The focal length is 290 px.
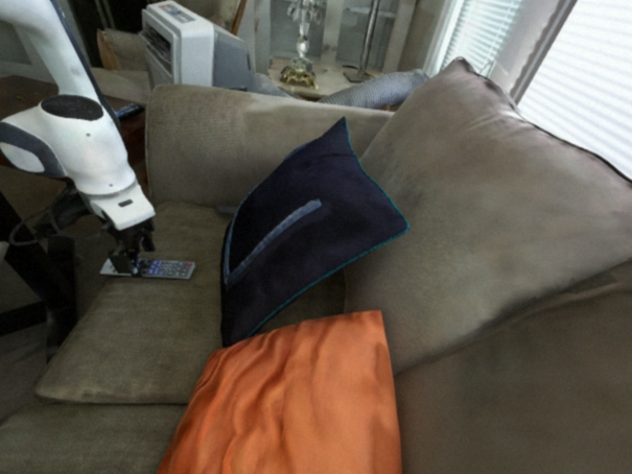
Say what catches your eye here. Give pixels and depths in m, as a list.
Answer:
- navy blue pillow (261, 277): 0.488 m
- table lamp (297, 70): 1.375 m
- silver remote (153, 271): 0.658 m

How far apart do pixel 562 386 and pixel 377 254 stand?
291 mm

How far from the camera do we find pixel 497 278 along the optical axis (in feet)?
1.106

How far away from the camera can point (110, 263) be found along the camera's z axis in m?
0.654

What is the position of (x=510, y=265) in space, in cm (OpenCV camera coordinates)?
(22.6, 3.3, 33.2)

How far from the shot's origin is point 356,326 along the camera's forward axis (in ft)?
1.357

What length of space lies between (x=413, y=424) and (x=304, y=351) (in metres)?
0.160

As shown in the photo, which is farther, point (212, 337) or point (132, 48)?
point (132, 48)

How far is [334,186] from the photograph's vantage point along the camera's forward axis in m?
0.463

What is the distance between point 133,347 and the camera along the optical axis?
541 millimetres

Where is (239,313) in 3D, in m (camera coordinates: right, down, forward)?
(-0.134, 0.135, 0.506)

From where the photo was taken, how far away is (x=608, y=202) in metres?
0.302

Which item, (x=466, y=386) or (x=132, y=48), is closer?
(x=466, y=386)

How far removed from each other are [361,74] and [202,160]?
125.0 cm

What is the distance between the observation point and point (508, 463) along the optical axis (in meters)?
0.238

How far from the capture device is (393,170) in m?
0.568

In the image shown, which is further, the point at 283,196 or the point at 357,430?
the point at 283,196

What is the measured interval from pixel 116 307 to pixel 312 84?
4.119ft
